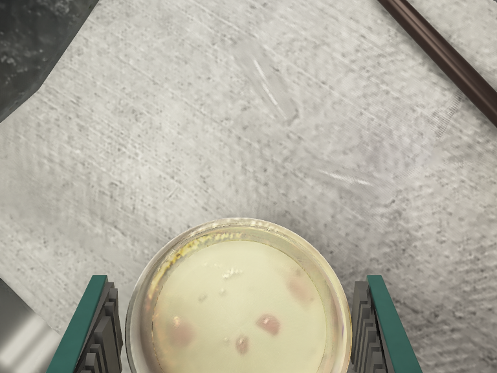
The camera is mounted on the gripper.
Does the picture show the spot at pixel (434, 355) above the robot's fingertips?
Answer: No.
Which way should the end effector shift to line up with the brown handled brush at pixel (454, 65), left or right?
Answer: Hmm, right.
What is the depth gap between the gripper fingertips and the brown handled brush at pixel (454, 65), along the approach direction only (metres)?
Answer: 0.079 m.
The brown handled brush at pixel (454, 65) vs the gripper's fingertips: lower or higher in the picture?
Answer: The brown handled brush at pixel (454, 65) is higher in the picture.
